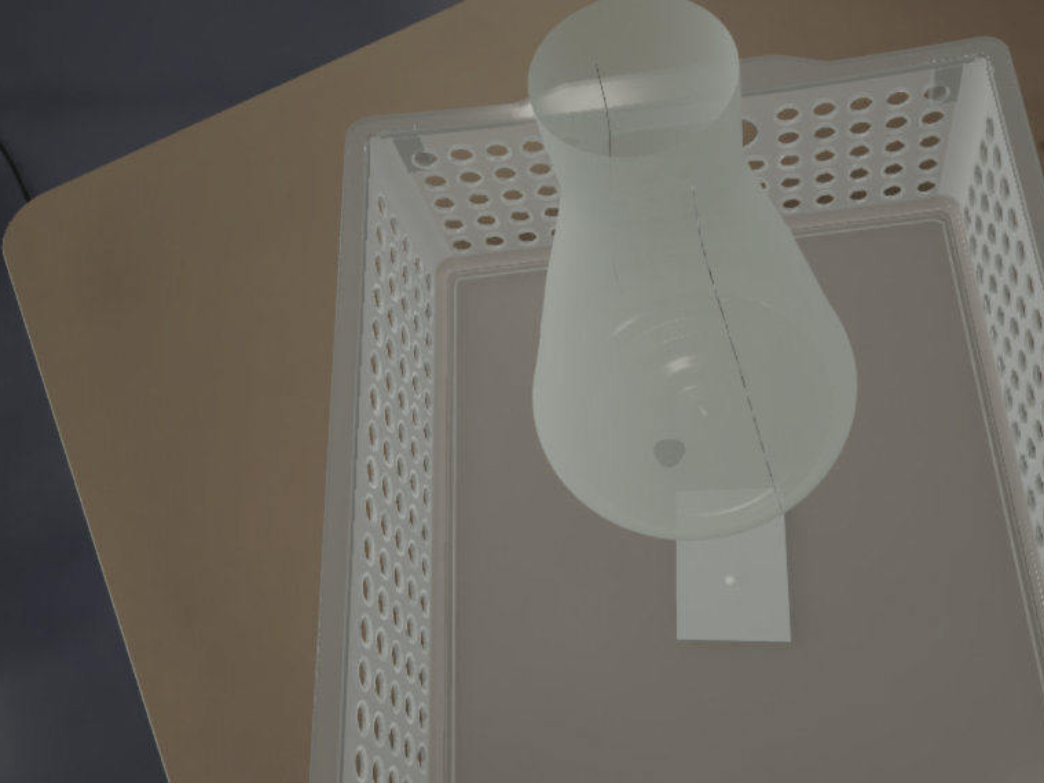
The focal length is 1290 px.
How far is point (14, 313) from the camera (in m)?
1.621
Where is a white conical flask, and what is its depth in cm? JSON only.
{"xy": [753, 376], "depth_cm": 35.2}
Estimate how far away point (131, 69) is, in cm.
179.9
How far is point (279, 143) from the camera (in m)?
0.515
